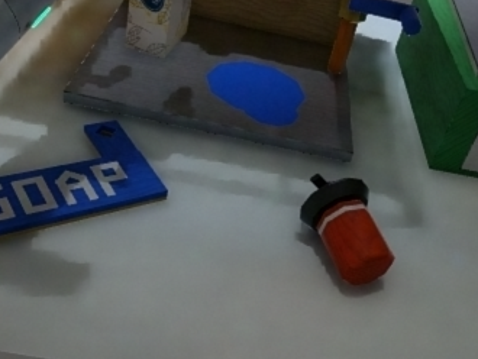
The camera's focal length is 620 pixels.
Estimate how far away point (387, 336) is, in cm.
34.8
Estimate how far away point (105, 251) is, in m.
0.35
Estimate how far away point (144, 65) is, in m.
0.49
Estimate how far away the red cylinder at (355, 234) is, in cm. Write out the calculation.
Real span ≈ 7.3 cm
Edges: (314, 175), (383, 274)
Span in the image = √((383 − 314)² + (274 − 175)²) = 121 px
Depth = focal length × real span / span in the image = 620 × 7.3 / 121 = 37.4 cm
